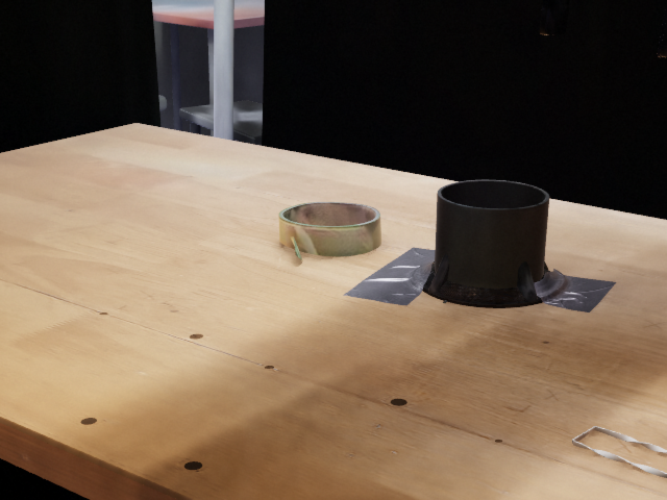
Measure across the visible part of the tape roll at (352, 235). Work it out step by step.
Real size ≈ 8.1 cm
Edges: (279, 234), (381, 224)
Size in pixels = √((381 - 279)² + (234 - 224)²) = 102 px
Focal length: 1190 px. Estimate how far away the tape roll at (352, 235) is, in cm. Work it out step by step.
Depth = focal length · real size / size in pixels = 1190 · 8.1 / 102 = 94.5 cm
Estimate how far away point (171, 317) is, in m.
0.80
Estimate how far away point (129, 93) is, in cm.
150.6
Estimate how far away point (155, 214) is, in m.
1.04
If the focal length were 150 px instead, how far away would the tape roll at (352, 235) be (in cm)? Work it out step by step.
Depth = focal length · real size / size in pixels = 150 · 8.1 / 102 = 11.9 cm
